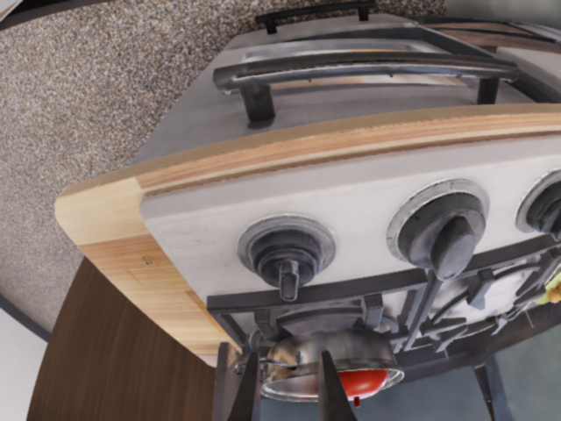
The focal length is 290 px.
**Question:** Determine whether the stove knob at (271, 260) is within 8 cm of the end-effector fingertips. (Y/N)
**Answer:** Y

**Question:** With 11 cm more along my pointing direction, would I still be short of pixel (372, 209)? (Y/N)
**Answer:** N

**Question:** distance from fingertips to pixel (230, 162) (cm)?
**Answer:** 8.3 cm

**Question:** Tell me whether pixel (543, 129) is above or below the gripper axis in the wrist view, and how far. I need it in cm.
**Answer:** 8.7 cm up

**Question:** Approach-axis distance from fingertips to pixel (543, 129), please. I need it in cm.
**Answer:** 4.5 cm

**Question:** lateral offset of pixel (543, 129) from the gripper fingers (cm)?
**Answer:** 13.4 cm to the right

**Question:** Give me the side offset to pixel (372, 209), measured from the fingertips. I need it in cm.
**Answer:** 3.7 cm to the right

